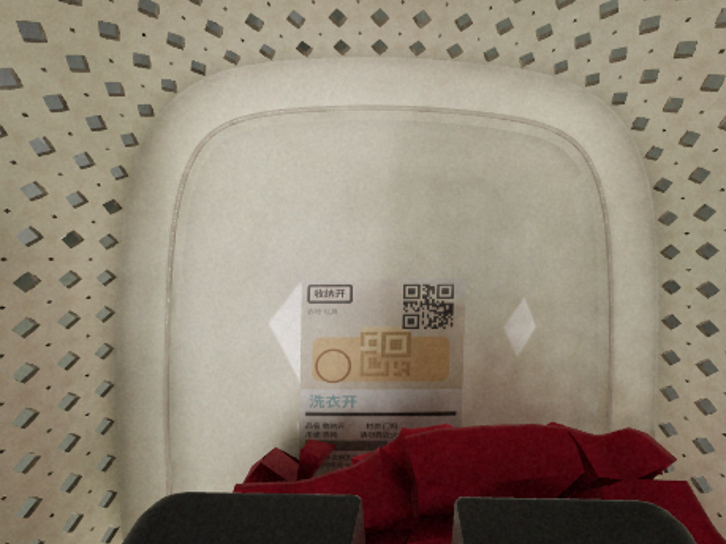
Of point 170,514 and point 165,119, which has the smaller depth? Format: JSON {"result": "point 170,514"}
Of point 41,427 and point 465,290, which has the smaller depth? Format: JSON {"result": "point 41,427"}
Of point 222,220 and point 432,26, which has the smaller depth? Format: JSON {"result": "point 432,26"}
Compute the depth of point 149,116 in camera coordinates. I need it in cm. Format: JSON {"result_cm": 19.0}
